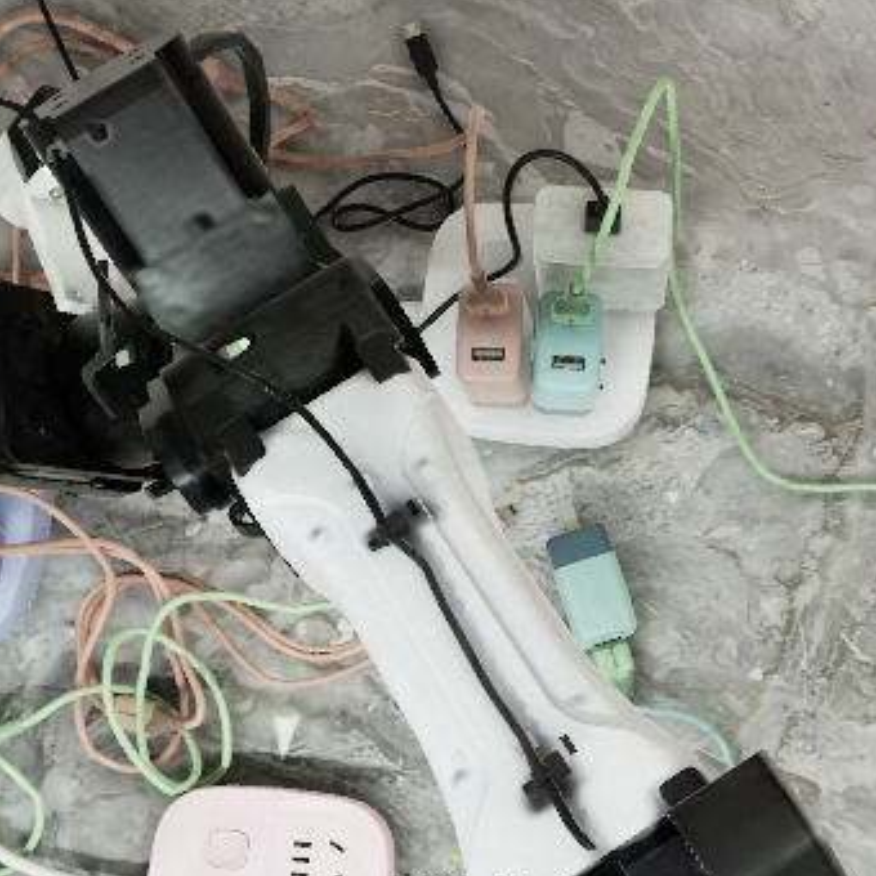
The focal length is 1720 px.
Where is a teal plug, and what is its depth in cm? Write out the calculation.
Position in the image: (583, 591)
Endpoints: (564, 608), (625, 588)
Size in pixels = sqrt((625 - 564)^2 + (608 - 588)^2) = 64 px
Actual size ≈ 2.7 cm
Depth = focal length * actual size / size in pixels = 1720 * 2.7 / 64 = 72.6 cm
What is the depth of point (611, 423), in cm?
72.5
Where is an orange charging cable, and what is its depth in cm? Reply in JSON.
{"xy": [91, 617], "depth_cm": 73.9}
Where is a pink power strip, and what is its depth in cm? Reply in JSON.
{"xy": [315, 872], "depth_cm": 70.9}
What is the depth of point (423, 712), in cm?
42.3
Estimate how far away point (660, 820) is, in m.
0.388
